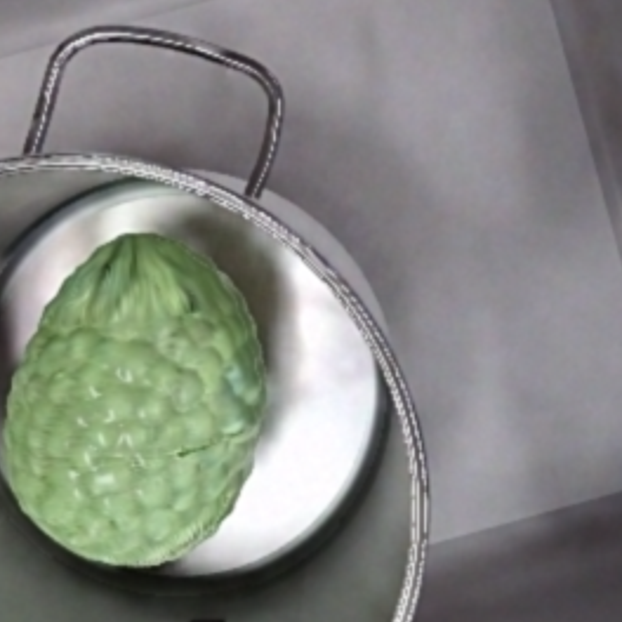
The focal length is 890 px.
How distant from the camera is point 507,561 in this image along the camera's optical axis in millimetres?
186

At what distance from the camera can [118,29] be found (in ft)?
0.382

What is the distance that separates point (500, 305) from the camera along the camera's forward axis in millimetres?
180

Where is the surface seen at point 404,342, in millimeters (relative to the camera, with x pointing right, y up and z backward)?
(19, -6, -182)

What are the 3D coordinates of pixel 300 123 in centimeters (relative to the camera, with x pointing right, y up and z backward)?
(-0.2, 3.8, -17.6)

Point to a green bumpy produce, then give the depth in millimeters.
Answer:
(123, 373), 139 millimeters

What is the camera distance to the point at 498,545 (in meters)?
0.187

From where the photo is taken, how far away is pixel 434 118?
0.174 m

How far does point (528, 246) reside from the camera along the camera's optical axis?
177 millimetres

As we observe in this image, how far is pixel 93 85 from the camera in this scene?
0.178 metres

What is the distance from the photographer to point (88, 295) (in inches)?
5.70
